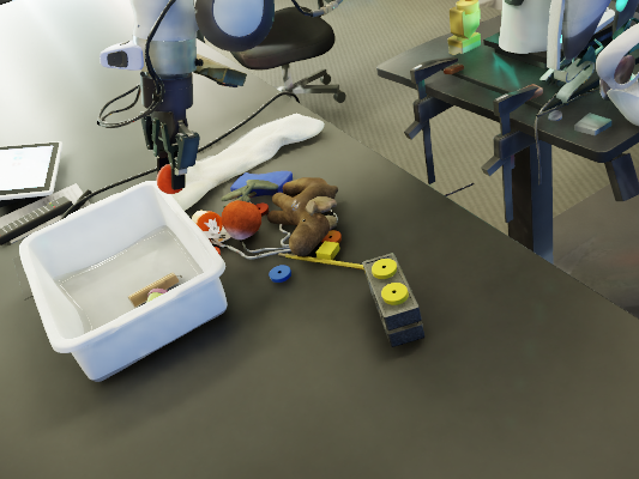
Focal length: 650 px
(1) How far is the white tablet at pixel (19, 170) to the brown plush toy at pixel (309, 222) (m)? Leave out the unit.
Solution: 0.81
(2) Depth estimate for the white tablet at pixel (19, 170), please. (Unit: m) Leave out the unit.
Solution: 1.50
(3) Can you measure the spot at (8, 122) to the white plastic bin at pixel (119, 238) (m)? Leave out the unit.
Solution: 0.96
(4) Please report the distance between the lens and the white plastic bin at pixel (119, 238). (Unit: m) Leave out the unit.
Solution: 1.21
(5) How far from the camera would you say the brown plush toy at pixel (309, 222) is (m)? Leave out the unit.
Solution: 1.08
